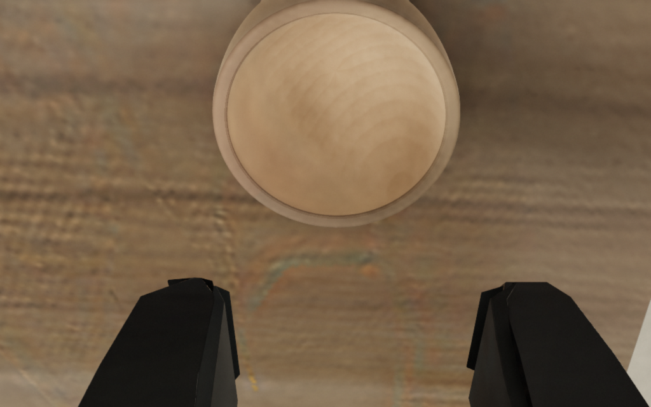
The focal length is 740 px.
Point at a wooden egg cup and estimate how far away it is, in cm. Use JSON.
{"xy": [330, 105], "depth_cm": 17.1}
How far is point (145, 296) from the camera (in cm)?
9.8
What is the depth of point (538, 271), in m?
0.226
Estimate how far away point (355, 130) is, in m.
0.170
